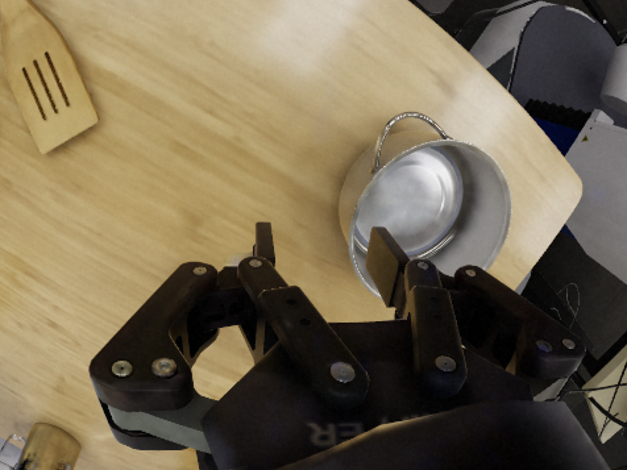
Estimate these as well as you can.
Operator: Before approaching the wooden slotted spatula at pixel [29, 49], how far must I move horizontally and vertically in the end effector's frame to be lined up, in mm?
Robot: Left: 195 millimetres, up: 108 millimetres
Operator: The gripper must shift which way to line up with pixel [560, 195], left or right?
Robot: Right
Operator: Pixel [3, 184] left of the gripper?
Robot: Yes
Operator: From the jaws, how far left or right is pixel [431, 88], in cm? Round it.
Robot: Right: 10 centimetres
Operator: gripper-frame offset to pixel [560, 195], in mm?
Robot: Right: 255 millimetres, down: 14 millimetres, forward: 96 millimetres
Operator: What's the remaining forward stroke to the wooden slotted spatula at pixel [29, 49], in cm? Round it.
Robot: 9 centimetres
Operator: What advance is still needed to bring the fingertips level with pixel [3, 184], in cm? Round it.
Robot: 10 centimetres
